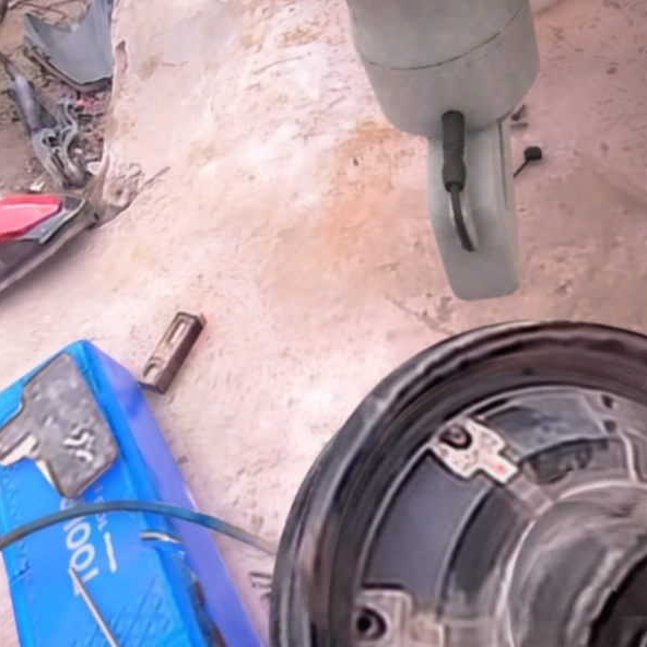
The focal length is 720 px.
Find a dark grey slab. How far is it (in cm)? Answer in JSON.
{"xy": [57, 415], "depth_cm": 50.4}
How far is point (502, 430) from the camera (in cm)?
30.0
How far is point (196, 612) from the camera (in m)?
0.39
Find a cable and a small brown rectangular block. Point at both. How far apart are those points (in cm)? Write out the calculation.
Cable: pixel (271, 550), depth ≈ 44.4 cm
Small brown rectangular block: pixel (188, 319), depth ≈ 59.2 cm
Offset in the image plane ≈ 16.0 cm
Depth offset = 59.2 - 44.4 = 14.8 cm
Total distance = √(offset in the image plane² + depth offset²) = √(16.0² + 14.8²) = 21.8 cm
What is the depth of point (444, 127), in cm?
35.1
